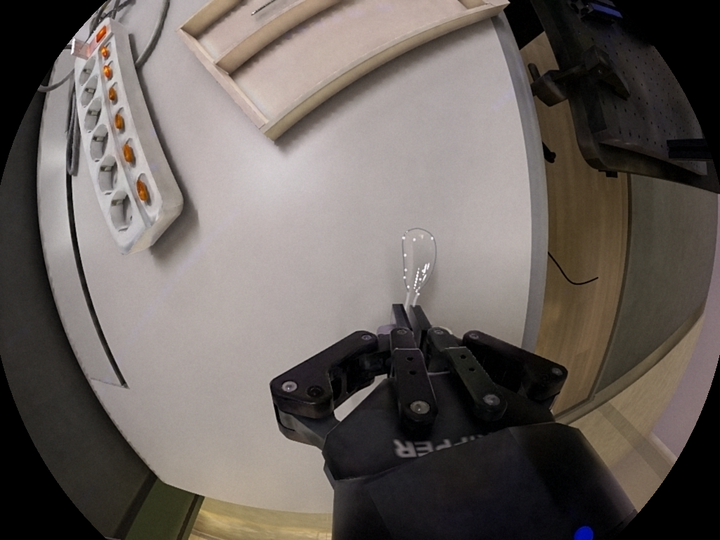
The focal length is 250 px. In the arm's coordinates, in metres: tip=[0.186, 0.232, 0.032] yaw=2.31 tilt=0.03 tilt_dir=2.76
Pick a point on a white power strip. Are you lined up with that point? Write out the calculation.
White power strip: pixel (129, 169)
Going straight down, the gripper lands at: (392, 293)
Offset right in the picture ≈ -0.238 m
Offset up in the picture ≈ 0.116 m
Picture right, in the arm's axes = (cos(yaw), sin(yaw)) = (cos(2.31), sin(2.31)) = (-0.674, 0.739)
Picture up, in the arm's axes = (-sin(yaw), cos(yaw)) = (-0.739, -0.674)
Move = offset right × picture right + offset up × picture up = -0.238 × (-0.674, 0.739) + 0.116 × (-0.739, -0.674) = (0.075, -0.254) m
New position = tip + move = (0.186, 0.232) + (0.075, -0.254) = (0.261, -0.022) m
Distance to move = √(0.075² + (-0.254)²) = 0.265 m
Lined up (within 0.02 m)? 0.265 ≥ 0.02, so no
